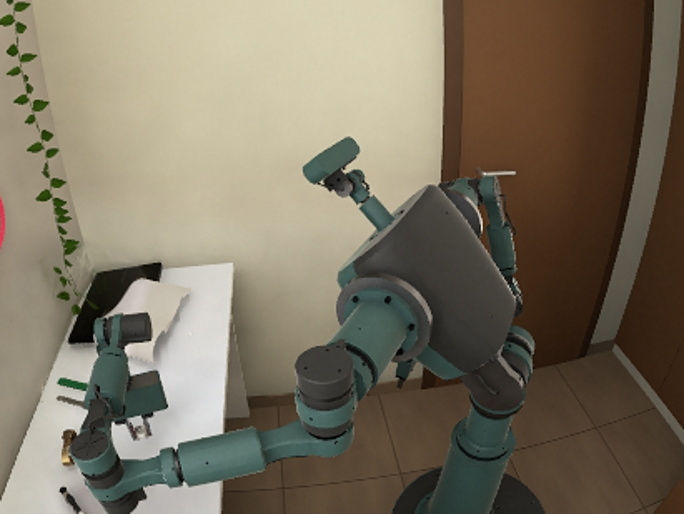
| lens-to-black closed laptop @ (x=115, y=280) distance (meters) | 1.52 |
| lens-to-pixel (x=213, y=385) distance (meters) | 1.15 |
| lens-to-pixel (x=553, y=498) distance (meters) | 1.59 |
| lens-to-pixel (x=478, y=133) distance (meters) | 1.57 |
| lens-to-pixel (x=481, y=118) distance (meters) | 1.54 |
